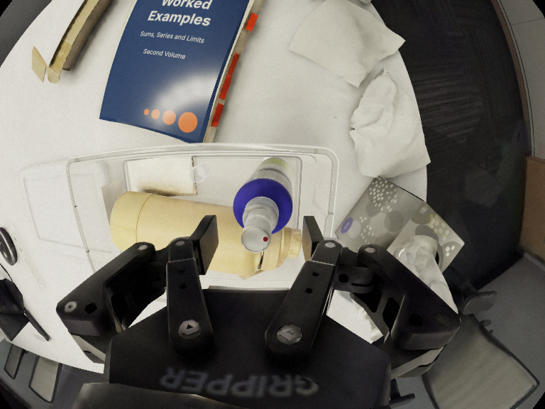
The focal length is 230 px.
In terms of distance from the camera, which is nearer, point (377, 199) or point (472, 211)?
point (377, 199)

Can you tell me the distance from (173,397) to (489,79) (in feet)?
5.960

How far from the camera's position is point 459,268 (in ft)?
4.169

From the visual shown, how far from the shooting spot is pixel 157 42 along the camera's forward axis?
0.716 ft

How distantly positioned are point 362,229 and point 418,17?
1323 millimetres

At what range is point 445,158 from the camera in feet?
3.320

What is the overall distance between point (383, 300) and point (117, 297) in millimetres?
113

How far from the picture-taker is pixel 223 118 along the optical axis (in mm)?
298

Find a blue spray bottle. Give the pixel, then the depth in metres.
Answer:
(278, 175), 0.211 metres

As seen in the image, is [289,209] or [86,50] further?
[86,50]

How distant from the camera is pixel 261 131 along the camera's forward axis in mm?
304

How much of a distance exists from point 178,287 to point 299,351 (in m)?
0.042

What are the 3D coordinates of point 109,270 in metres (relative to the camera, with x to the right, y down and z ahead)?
(-0.067, 0.027, 0.074)

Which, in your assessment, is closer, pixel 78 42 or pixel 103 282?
pixel 103 282

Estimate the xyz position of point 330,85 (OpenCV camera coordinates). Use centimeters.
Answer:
(8.1, -16.6, 28.2)

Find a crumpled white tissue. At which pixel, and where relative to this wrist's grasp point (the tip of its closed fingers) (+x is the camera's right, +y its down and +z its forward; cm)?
(381, 140), offset (15.2, -9.8, 11.8)

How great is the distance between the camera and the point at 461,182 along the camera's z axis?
1054 mm

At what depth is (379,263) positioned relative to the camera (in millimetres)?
84

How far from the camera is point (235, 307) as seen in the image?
67 millimetres
